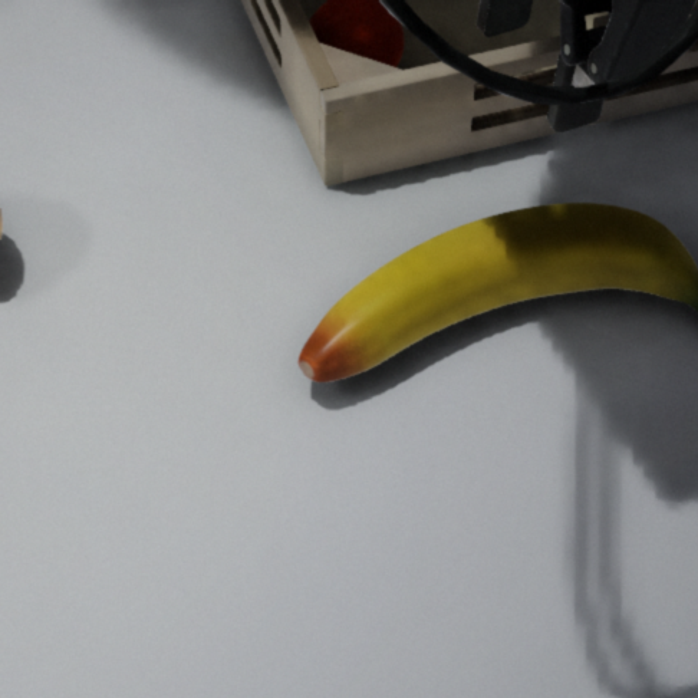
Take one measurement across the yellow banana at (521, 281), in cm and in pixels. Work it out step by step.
Actual size ≈ 15.6 cm
Endpoints: (330, 307), (693, 259)
Size in pixels = √((693 - 330)² + (307 - 259)²) = 366 px
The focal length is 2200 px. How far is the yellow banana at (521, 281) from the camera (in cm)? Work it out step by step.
Distance = focal length × actual size / size in pixels = 2200 × 15.6 / 366 = 93.8 cm
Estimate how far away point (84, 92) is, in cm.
99.1
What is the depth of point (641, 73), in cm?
67.5
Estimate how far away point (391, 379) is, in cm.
90.6
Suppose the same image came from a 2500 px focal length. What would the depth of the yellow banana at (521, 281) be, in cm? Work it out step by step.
Distance = focal length × actual size / size in pixels = 2500 × 15.6 / 366 = 106.6 cm
